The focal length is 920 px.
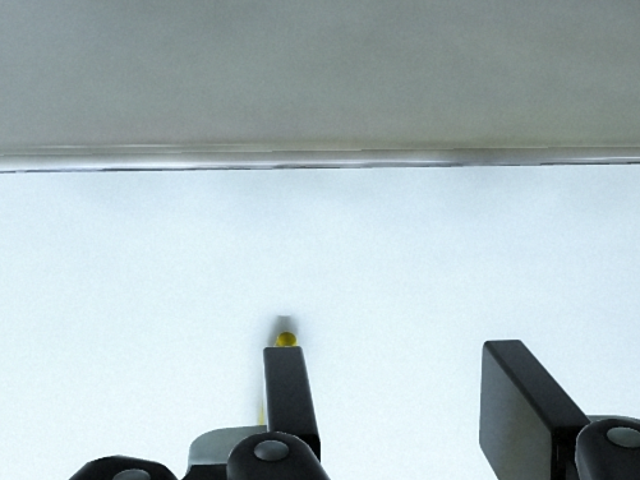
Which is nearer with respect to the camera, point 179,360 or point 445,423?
point 179,360

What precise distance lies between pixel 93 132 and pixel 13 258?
3.5 centimetres

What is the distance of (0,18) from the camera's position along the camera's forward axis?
18.6 centimetres

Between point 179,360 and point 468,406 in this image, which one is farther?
point 468,406

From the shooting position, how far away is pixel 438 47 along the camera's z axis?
18.9 centimetres

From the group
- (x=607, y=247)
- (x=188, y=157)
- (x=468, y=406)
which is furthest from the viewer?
(x=468, y=406)

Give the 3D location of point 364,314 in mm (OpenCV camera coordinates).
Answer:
(10, 17, 208)

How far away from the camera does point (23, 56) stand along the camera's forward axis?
0.584 ft

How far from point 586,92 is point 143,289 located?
99 millimetres

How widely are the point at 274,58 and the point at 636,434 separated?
98 millimetres

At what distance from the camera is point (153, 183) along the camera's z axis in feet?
0.554

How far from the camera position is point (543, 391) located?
0.148m

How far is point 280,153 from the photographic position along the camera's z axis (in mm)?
167

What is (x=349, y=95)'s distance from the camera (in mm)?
177

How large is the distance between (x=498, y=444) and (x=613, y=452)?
1.54 inches

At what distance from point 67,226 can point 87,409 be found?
6.9 cm

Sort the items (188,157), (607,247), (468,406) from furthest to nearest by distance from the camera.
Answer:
(468,406) → (607,247) → (188,157)

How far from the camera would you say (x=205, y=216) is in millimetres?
177

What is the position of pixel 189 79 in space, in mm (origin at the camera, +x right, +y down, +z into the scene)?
(-26, -31, 177)

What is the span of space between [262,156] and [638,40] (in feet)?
0.286

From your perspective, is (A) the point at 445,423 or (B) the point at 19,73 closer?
(B) the point at 19,73

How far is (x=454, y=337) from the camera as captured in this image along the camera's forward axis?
0.218 meters

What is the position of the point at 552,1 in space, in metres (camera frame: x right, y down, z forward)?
(0.051, -0.053, 0.203)
